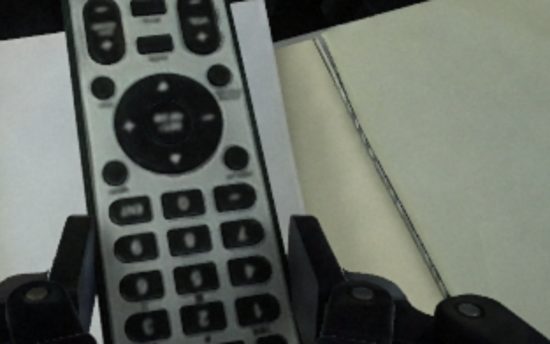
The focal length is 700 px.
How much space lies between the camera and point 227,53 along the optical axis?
200 mm

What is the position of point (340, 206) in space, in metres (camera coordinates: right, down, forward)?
(0.029, 0.016, 0.335)

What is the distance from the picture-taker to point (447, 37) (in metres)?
0.38

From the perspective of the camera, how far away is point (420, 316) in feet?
0.48

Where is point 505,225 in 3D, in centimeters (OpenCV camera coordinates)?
(10.5, 2.4, 34.7)

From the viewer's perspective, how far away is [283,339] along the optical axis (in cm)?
17.6

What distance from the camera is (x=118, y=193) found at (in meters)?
0.18

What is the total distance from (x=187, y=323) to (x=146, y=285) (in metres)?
0.01

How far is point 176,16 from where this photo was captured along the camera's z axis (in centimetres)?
20.0

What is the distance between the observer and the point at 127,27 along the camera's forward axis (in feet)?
0.64

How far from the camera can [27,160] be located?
305mm

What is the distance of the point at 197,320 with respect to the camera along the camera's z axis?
17.2 cm

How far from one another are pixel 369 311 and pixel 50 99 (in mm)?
226

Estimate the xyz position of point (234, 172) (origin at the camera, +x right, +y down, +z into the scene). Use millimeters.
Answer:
(-11, 0, 188)
